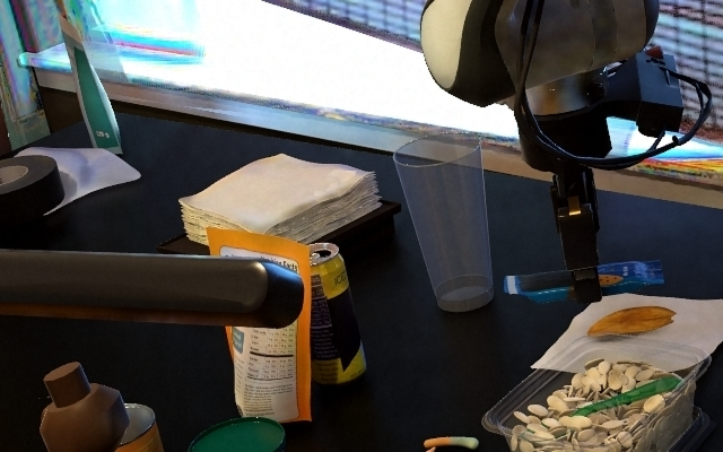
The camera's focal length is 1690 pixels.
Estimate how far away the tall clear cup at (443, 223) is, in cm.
180.4
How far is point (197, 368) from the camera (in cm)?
180.6
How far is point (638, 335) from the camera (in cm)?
167.2
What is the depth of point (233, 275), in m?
0.738
